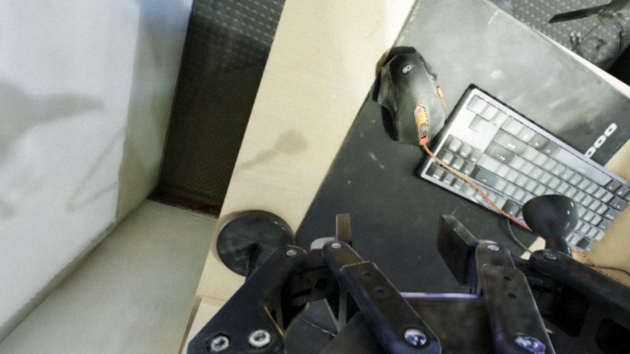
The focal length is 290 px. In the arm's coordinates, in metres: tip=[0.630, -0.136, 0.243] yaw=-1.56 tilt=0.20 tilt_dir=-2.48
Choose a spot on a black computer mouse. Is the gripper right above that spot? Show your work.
Black computer mouse: pixel (412, 92)
Where the gripper would land: (338, 124)
Error right in the image ≈ 0.084 m
Error up in the image ≈ 0.046 m
Image right, in the arm's axes = (cos(yaw), sin(yaw)) = (cos(-1.56), sin(-1.56)) = (0.011, -1.000)
Image up, in the arm's axes = (-sin(yaw), cos(yaw)) = (1.000, 0.011)
Move = error right × image right + error up × image up = 0.084 × (0.011, -1.000) + 0.046 × (1.000, 0.011) = (0.047, -0.083) m
Target = tip + move = (0.630, -0.136) + (0.047, -0.083) = (0.677, -0.219) m
Distance to move = √(0.047² + (-0.083)²) = 0.095 m
Lined up (within 0.02 m)? 0.095 ≥ 0.02, so no
